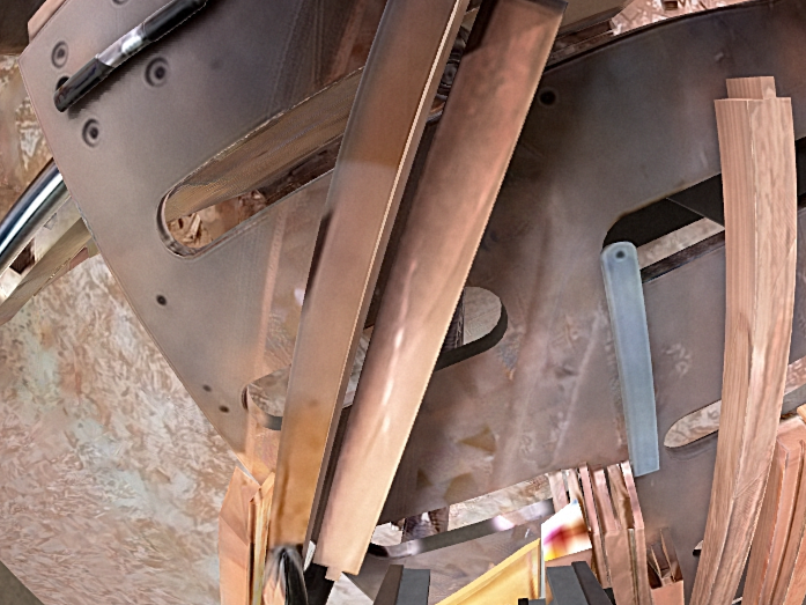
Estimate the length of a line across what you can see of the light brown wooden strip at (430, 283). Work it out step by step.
Actual size ≈ 3.6 cm
Endpoints: (390, 269), (460, 294)
Size in pixels = √((460 − 390)² + (294 − 269)²) = 74 px
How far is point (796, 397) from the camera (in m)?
0.300
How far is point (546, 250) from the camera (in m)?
0.256
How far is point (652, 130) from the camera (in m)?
0.229
